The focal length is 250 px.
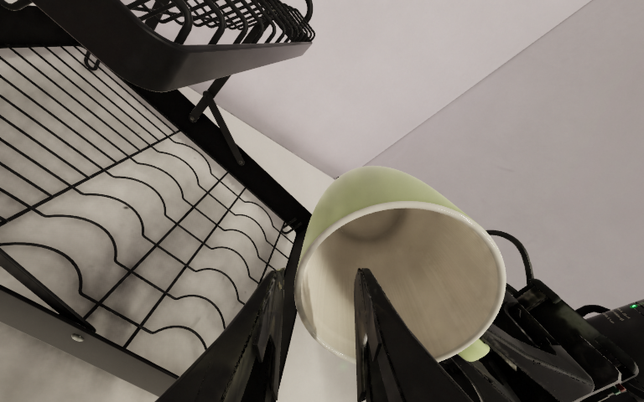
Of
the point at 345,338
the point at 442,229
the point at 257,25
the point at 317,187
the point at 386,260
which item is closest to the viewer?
the point at 345,338

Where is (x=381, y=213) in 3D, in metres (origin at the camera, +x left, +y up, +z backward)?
(-0.045, -0.010, -0.189)

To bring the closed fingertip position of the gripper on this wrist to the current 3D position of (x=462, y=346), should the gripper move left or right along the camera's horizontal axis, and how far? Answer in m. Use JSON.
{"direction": "right", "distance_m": 0.061}

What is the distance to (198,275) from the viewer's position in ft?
0.999

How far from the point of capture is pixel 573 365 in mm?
137

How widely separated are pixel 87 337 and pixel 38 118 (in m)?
0.255

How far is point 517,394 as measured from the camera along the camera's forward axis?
0.156 m

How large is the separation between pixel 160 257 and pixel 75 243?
0.072 metres

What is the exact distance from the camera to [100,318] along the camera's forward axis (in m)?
0.219

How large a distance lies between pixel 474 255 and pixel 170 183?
14.30 inches

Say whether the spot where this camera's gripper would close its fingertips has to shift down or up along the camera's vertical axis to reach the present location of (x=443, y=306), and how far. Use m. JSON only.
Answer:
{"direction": "down", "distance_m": 0.022}

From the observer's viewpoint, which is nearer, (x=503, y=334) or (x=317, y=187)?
(x=503, y=334)

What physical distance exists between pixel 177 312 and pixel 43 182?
0.180 meters

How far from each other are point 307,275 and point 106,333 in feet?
0.719

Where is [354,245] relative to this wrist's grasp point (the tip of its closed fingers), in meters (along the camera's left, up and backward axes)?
(-0.026, -0.004, -0.094)

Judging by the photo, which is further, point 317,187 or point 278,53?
point 317,187

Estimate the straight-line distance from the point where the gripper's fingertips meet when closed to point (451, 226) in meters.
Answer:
0.077

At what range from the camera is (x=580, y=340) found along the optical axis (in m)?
0.154

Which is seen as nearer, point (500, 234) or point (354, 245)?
point (354, 245)

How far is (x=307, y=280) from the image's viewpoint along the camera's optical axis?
0.389 feet

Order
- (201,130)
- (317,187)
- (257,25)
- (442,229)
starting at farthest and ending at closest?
(317,187) → (201,130) → (257,25) → (442,229)

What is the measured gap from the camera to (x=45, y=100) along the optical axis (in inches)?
11.05

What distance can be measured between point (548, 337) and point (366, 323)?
0.156 metres

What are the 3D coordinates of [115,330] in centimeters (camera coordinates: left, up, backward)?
(18.3, -11.5, -22.2)

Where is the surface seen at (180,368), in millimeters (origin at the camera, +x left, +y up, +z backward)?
(137, -163, -243)

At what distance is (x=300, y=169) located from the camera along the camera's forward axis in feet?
2.149

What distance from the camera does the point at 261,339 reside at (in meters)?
0.065
